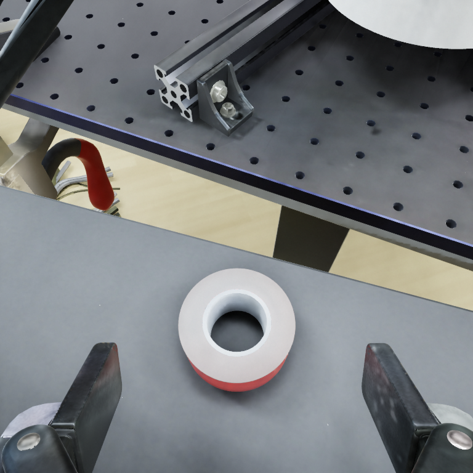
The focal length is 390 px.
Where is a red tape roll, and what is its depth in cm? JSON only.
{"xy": [269, 353], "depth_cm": 16.5}
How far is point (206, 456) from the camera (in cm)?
16.9
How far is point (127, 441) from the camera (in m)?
0.17
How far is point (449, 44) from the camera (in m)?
0.23
